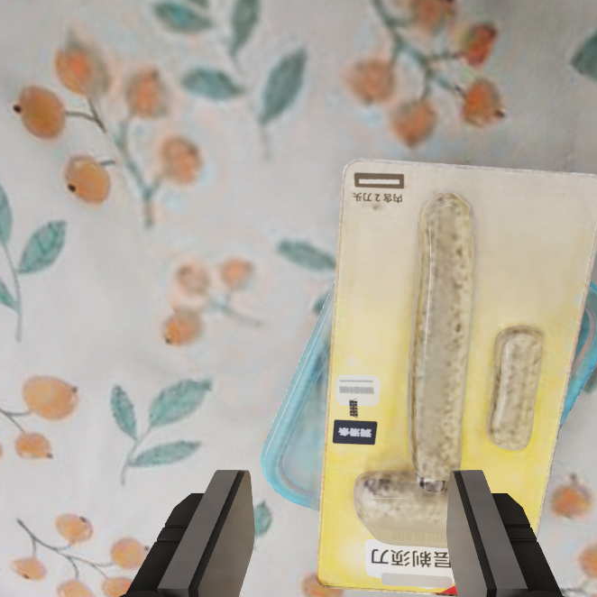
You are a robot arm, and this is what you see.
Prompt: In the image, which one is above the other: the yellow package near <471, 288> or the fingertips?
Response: the yellow package near <471, 288>

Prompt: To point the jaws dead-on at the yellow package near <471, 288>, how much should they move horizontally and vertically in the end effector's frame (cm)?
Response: right by 4.2, up by 3.0

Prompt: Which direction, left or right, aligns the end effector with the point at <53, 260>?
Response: left

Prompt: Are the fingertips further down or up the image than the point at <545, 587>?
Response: up

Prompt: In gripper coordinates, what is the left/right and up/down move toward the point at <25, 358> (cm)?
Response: left by 16.9, down by 2.3

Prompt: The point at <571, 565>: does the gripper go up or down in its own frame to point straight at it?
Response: down

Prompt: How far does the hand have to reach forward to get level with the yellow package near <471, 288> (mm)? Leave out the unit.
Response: 90

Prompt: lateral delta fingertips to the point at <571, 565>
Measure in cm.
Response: right by 12.3

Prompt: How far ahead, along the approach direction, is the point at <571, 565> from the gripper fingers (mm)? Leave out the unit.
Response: 152

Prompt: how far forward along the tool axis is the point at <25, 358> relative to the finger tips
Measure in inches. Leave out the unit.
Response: 6.0

